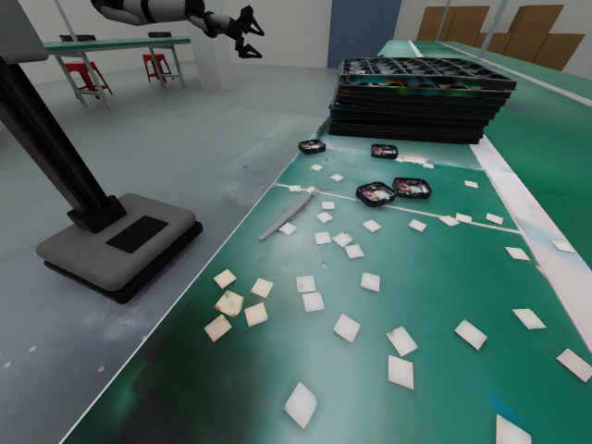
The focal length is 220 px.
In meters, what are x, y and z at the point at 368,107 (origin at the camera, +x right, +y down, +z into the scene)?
(0.136, -0.214, 0.419)

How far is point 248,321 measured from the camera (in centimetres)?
17.0

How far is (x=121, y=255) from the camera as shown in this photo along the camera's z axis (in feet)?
2.94

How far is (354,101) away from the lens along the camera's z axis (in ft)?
1.36

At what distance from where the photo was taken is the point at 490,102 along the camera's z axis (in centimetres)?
38.0

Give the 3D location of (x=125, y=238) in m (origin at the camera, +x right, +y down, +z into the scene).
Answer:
(-0.732, 0.069, 0.959)

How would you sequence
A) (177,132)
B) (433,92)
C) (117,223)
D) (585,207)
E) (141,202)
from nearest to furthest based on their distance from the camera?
(585,207) < (433,92) < (117,223) < (141,202) < (177,132)

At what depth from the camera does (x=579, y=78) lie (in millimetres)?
1005

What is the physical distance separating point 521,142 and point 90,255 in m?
1.38

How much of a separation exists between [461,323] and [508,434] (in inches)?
2.44

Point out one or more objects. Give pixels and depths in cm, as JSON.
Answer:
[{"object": "off-white square", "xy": [212, 328], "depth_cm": 16.6}, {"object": "black pocket tray", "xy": [412, 67], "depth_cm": 47.1}]

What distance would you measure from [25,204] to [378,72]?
2212 millimetres

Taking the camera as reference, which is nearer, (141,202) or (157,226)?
(157,226)

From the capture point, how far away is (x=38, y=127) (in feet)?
2.46

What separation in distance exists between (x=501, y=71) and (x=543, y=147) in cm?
112.9

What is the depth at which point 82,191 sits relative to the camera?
91.1 centimetres

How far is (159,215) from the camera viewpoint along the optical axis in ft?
3.57

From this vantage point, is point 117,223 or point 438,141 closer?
point 438,141
